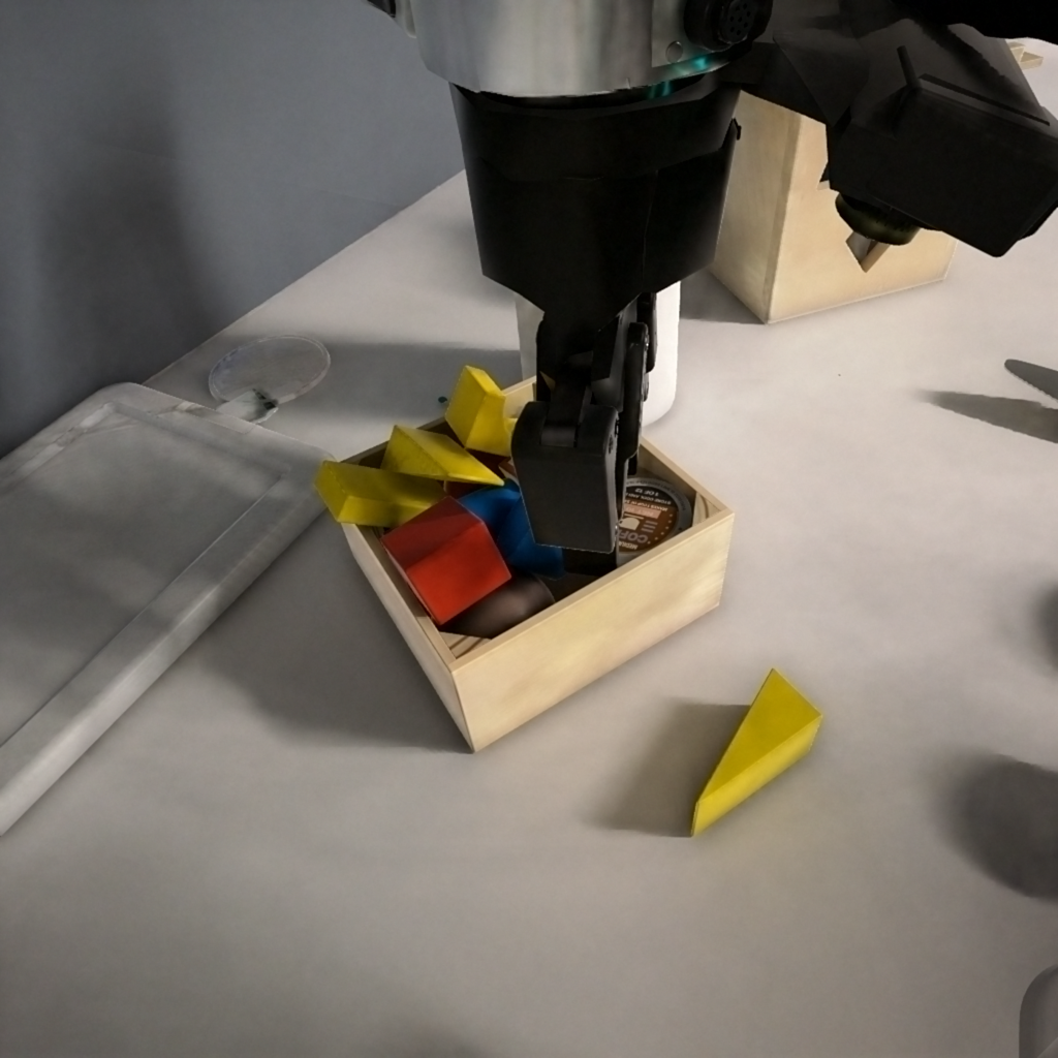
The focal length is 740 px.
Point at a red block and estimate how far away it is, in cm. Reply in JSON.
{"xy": [466, 570], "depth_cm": 27.2}
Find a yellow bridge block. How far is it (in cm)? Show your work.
Location: (478, 410)
Endpoints: (474, 449), (490, 378)
Size in the image = sqrt((490 - 474)^2 + (449 - 378)^2) = 73 px
Actual size ≈ 3.3 cm
Distance from the camera = focal length * actual size / size in the image = 740 * 3.3 / 73 = 33.5 cm
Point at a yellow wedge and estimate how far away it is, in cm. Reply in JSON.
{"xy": [418, 461], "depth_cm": 31.9}
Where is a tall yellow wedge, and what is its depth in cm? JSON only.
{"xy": [759, 751], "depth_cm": 26.2}
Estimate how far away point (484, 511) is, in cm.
31.0
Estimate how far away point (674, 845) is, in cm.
27.1
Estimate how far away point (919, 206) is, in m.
0.142
